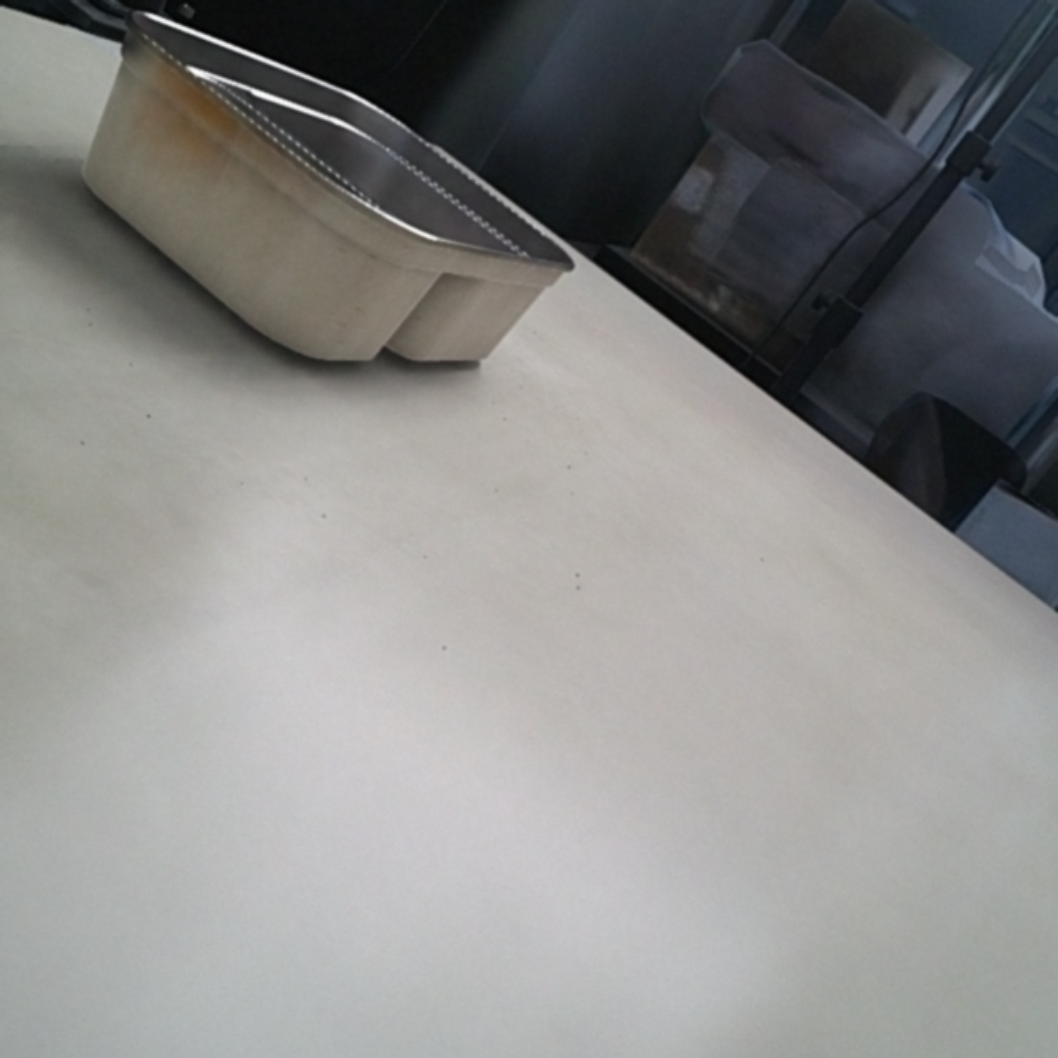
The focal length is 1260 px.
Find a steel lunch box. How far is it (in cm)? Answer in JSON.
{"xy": [230, 124], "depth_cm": 43.7}
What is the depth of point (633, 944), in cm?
28.1
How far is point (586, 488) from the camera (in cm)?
54.9
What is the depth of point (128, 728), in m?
0.24
